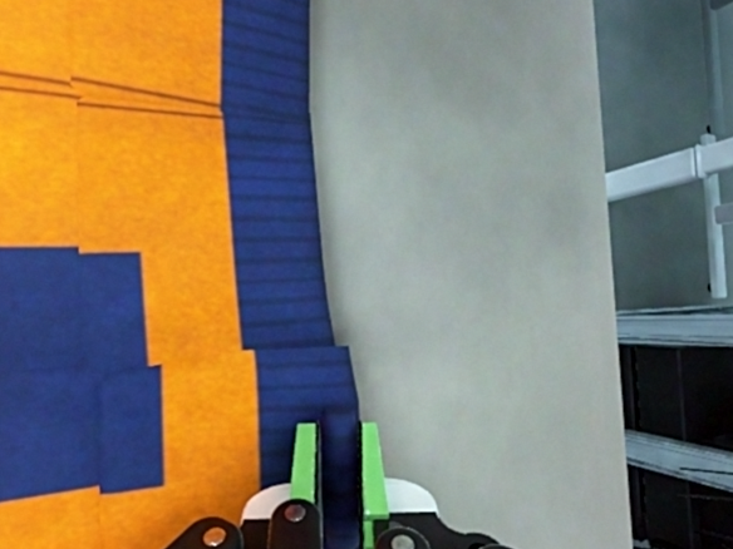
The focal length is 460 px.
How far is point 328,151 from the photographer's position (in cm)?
17.7

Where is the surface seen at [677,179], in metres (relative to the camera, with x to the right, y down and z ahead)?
(0.709, -0.216, 1.158)

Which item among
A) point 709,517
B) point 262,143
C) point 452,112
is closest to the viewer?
point 262,143

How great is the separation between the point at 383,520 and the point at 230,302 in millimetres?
79

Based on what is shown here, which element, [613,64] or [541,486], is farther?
[613,64]

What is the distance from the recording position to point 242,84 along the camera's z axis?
15.7cm

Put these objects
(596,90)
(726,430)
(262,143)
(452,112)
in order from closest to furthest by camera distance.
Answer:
(262,143)
(452,112)
(596,90)
(726,430)

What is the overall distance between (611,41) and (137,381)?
2015 mm

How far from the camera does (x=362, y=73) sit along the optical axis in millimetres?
187

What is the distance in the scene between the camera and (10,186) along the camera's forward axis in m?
0.121

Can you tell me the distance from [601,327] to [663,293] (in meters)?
1.774

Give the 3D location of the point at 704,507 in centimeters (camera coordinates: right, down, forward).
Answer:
(67.1, 46.8, 97.7)

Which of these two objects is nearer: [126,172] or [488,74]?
[126,172]

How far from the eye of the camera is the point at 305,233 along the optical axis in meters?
0.162

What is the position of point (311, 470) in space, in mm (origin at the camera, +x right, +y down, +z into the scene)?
(-15, 53, 122)

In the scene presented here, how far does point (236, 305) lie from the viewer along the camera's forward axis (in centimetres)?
14.7

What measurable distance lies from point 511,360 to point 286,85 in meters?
0.148

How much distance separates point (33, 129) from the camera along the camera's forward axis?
125 mm

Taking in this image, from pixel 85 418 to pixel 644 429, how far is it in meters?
1.190

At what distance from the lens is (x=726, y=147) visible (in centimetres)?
107.8

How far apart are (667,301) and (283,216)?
1944 millimetres

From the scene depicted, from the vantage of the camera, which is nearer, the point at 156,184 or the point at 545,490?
the point at 156,184

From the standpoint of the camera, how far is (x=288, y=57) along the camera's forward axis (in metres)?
0.166
